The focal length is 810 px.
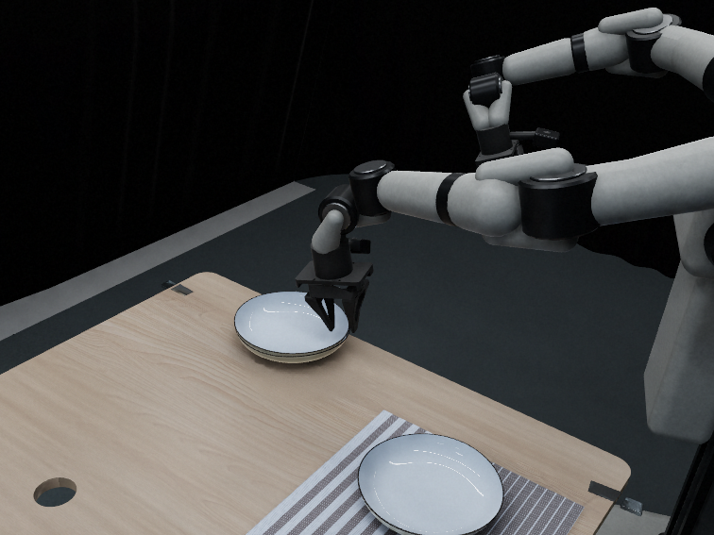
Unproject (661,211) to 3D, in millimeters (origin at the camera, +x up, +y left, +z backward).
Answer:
(60, -332, -890)

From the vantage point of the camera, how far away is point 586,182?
0.868 meters

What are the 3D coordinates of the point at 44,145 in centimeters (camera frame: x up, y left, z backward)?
(33.8, 87.3, -230.7)

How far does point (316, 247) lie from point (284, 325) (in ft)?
0.649

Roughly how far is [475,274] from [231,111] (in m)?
1.031

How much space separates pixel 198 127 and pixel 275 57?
1.314 feet

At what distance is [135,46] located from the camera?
93.75 inches

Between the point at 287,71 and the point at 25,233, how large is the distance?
1.129m

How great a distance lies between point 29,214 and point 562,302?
1.720m

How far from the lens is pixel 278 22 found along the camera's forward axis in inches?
113.04

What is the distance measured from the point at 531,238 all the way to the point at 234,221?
2.306 m

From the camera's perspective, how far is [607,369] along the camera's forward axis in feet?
7.956

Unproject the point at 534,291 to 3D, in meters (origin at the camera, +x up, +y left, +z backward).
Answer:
(-0.084, -0.615, -2.810)

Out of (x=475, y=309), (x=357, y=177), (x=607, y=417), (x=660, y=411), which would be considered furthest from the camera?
(x=475, y=309)

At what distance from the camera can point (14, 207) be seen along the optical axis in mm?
2350

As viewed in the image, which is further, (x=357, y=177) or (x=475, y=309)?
(x=475, y=309)

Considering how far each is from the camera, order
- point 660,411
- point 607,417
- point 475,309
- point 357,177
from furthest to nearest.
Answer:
1. point 475,309
2. point 607,417
3. point 660,411
4. point 357,177

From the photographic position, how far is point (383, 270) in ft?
9.418

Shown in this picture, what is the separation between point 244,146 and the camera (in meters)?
3.059

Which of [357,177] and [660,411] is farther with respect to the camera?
[660,411]

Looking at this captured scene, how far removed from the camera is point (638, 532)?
158.7 cm

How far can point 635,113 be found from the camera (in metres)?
2.829
